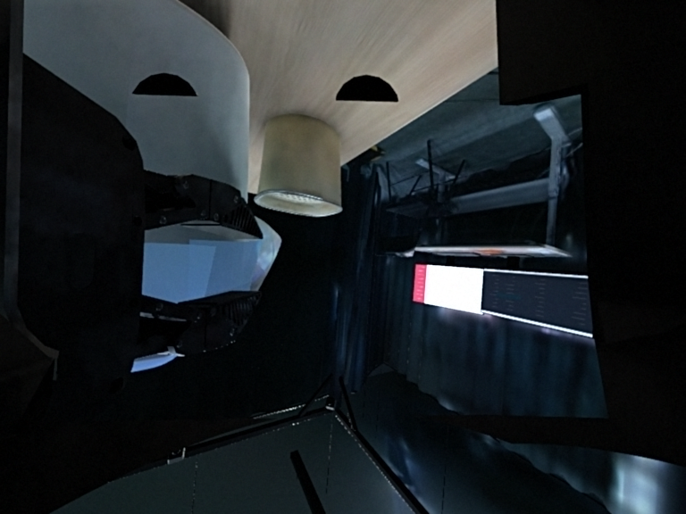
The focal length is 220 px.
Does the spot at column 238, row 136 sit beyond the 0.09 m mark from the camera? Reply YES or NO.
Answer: YES.
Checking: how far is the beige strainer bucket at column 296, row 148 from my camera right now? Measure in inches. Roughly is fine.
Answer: 13 in.
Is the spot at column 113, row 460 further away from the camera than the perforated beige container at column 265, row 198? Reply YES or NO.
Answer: NO.
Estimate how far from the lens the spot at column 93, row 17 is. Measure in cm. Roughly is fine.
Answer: 13 cm.
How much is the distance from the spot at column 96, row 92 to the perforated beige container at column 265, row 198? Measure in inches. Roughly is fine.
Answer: 12 in.
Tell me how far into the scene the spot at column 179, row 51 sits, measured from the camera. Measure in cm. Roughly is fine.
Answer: 15 cm.
